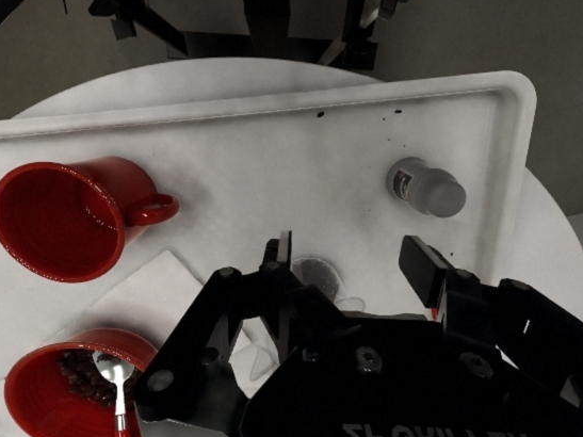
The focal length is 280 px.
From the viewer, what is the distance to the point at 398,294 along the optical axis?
321 millimetres

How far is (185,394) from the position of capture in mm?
68

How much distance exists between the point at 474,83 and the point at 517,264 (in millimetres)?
211

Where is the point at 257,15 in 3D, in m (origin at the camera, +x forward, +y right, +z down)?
(0.462, -0.058, -0.344)

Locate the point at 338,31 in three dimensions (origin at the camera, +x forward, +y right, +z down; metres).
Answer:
(0.850, 0.143, -0.578)

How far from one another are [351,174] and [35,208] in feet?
0.884

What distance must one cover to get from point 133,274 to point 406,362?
11.65 inches

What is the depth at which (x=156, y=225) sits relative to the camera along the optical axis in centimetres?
28.3

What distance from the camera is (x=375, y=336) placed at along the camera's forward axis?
88mm

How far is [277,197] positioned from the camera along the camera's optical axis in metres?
0.276

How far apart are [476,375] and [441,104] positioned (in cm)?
24.7

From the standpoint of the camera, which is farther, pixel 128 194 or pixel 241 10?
pixel 241 10

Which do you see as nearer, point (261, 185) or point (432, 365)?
point (432, 365)

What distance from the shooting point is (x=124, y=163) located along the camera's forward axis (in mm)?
242

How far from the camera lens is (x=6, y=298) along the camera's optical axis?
309 millimetres

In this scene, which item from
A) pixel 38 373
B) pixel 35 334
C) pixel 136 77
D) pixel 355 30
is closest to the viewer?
pixel 355 30

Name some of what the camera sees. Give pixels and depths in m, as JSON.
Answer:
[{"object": "red bowl", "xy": [34, 398], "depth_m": 0.302}, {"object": "grey shaker", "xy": [411, 185], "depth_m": 0.226}, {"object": "red mug", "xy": [101, 214], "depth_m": 0.276}]

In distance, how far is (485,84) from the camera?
0.223 meters
